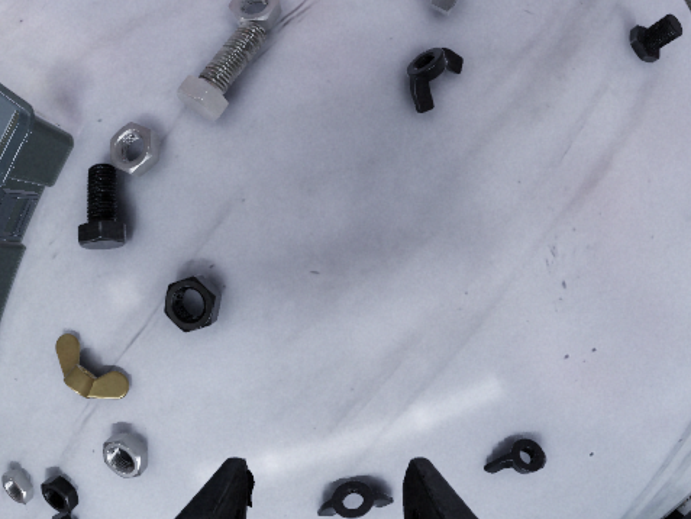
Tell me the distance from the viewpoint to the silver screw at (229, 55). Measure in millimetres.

Roughly 149 mm

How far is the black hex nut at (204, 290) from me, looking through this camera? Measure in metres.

Roughly 0.156 m

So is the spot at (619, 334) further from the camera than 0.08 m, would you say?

Yes

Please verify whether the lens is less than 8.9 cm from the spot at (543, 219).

No

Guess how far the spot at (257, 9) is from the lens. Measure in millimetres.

Roughly 164 mm

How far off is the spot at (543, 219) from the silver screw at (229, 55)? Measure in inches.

Roughly 6.8 in

